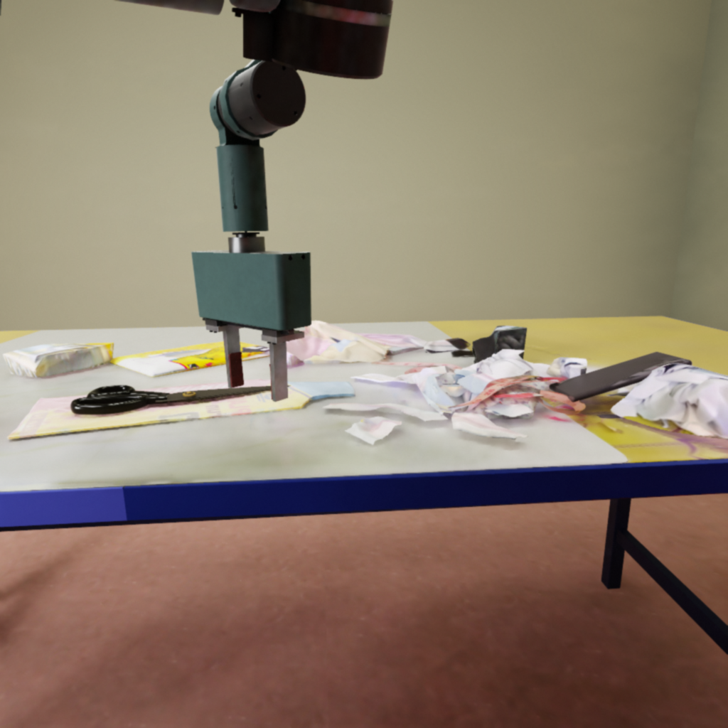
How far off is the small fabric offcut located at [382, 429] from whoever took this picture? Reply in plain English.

That's 60.1 cm.

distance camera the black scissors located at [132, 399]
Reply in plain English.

The black scissors located at [132, 399] sits about 70.0 cm away.

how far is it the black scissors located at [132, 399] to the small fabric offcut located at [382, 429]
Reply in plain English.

Roughly 34.3 cm in a straight line.

